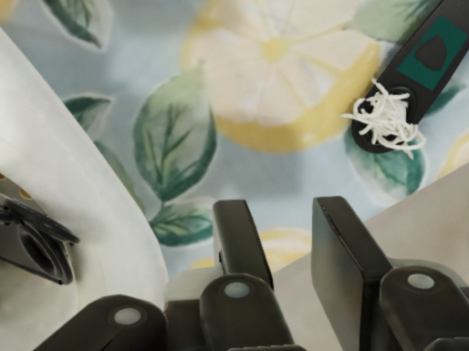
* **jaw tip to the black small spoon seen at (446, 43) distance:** 15.4 cm
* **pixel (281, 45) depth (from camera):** 29.7 cm
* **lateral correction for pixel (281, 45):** right
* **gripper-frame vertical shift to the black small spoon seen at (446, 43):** up 1.8 cm
